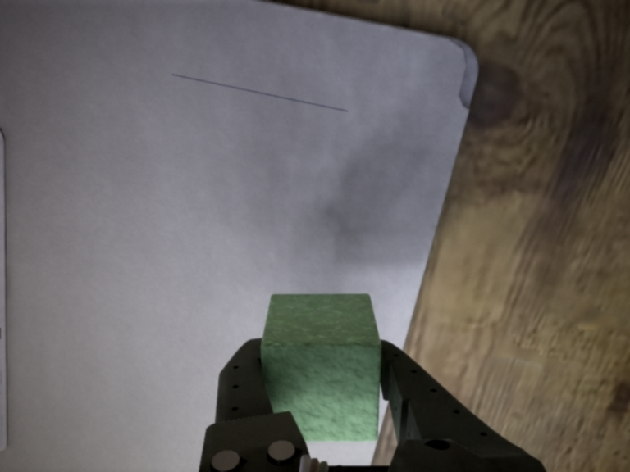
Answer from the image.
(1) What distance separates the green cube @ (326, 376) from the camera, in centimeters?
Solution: 14.0cm
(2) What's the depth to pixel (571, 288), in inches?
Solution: 8.9in
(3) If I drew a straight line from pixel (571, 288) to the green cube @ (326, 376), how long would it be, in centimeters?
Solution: 14.4cm
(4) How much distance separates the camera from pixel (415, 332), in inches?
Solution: 9.3in
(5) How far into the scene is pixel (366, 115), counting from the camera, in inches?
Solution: 7.5in
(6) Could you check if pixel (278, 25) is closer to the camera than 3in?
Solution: nope
